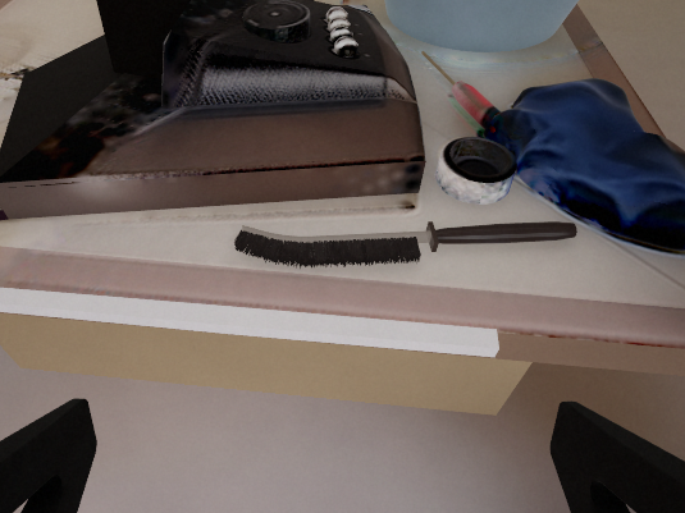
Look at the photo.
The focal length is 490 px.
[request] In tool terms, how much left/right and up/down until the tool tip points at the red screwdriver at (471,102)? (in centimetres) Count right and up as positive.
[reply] [+13.5, +1.5]
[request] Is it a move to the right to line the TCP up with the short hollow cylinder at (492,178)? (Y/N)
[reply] Y
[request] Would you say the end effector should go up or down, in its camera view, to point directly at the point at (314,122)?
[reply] up
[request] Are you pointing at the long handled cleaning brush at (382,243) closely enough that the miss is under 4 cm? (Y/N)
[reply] N
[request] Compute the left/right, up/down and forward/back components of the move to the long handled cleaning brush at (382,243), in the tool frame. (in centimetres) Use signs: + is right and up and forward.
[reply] [+4.5, -5.4, +20.9]
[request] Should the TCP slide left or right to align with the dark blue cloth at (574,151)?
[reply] right
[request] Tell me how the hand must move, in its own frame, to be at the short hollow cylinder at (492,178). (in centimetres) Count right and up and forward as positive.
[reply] [+12.5, -2.2, +25.0]
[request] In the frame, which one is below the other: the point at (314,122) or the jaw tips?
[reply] the jaw tips
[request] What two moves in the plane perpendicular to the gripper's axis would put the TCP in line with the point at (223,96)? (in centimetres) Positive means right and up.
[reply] [-7.0, +2.6]
